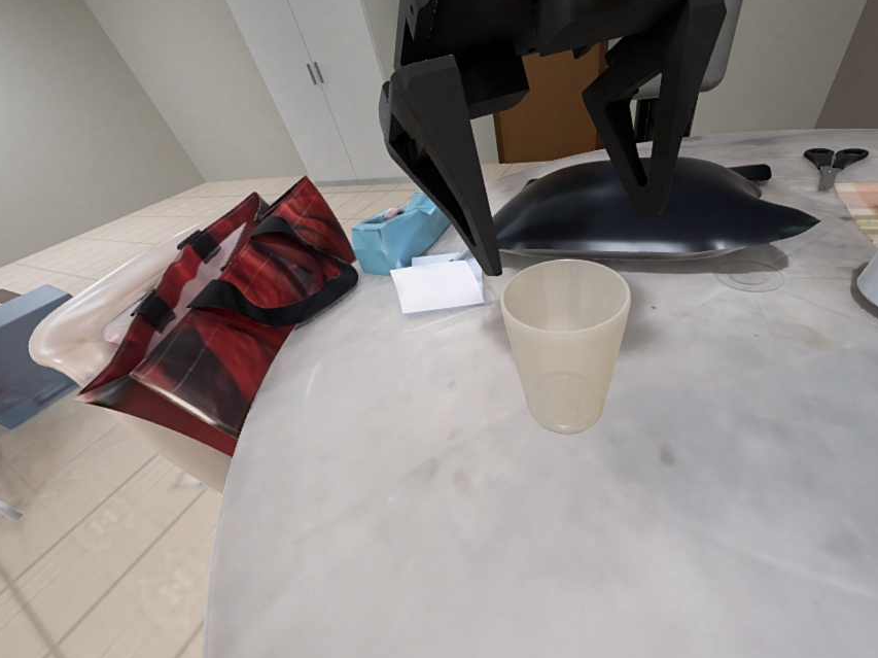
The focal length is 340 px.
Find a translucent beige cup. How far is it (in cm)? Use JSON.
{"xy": [554, 338], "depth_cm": 16.2}
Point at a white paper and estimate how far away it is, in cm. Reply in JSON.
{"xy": [453, 288], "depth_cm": 34.9}
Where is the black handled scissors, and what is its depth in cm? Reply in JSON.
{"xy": [828, 179], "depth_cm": 40.6}
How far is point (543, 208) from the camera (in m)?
0.38
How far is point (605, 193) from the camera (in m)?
0.36
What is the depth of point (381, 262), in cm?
42.9
